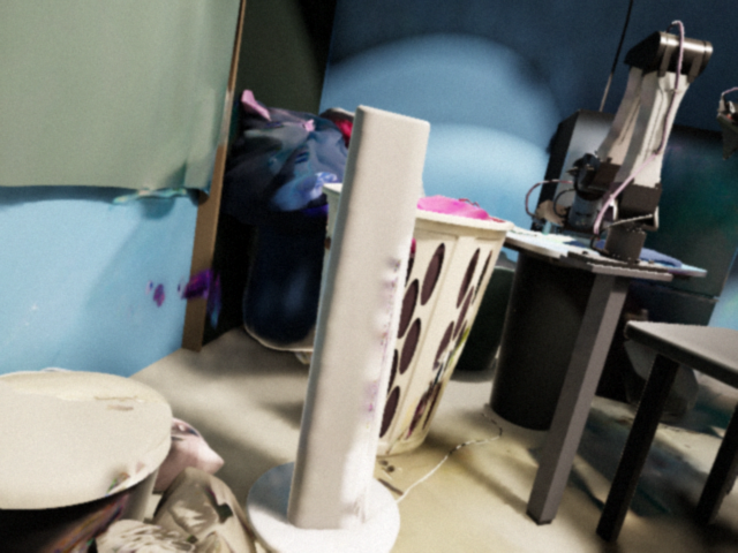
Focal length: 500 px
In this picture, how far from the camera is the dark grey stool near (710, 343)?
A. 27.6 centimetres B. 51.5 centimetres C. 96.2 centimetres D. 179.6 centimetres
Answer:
C. 96.2 centimetres
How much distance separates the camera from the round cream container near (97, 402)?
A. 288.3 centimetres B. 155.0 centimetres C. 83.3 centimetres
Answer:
C. 83.3 centimetres
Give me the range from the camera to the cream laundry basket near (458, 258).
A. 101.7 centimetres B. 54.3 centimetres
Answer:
A. 101.7 centimetres
